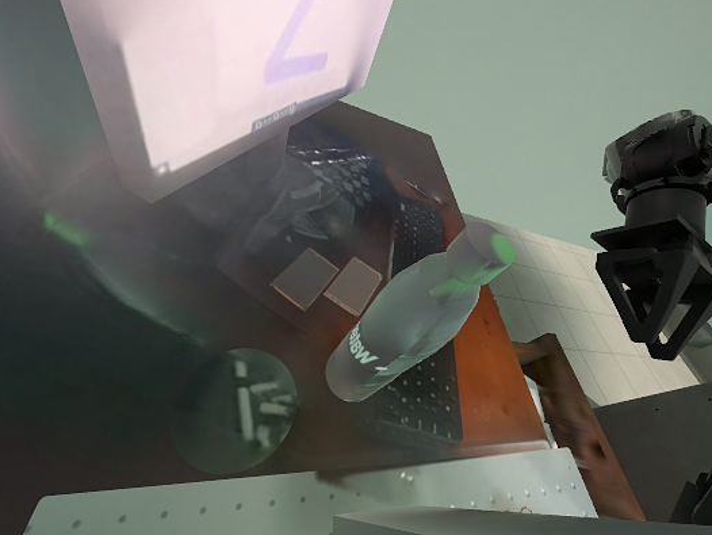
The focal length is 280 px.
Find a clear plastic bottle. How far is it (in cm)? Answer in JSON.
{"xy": [390, 340], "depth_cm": 20.4}
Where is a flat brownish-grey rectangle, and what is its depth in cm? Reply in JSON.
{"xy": [356, 275], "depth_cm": 43.3}
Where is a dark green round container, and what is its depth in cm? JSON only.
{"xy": [248, 383], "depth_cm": 27.2}
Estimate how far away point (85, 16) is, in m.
0.142
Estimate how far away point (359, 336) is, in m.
0.241
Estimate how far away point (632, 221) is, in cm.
28.6
